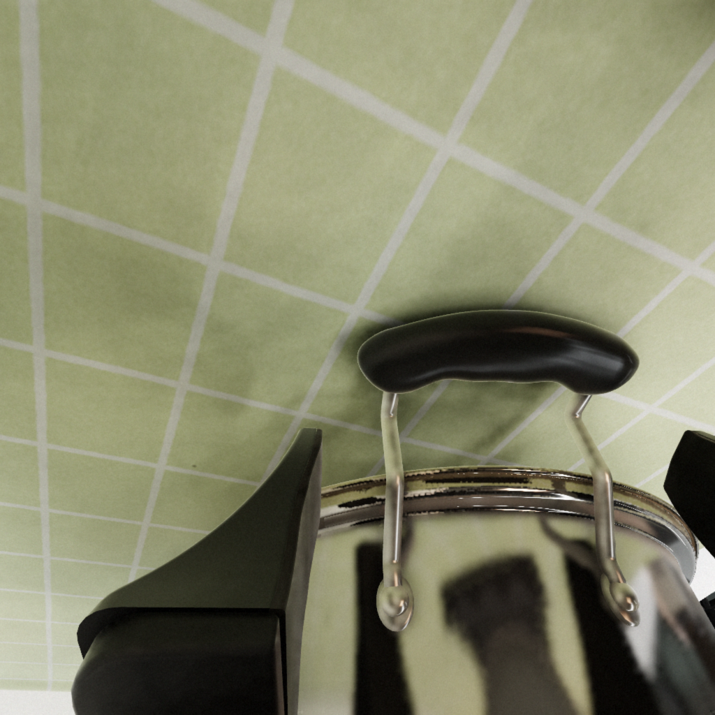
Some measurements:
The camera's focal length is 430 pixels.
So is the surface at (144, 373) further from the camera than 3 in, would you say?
yes
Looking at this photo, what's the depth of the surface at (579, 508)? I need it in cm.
13.3 cm
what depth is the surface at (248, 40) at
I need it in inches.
3.1 in
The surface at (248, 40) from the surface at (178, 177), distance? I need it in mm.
31 mm
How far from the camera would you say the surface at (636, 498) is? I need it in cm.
14.0 cm
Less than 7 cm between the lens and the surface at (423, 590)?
no
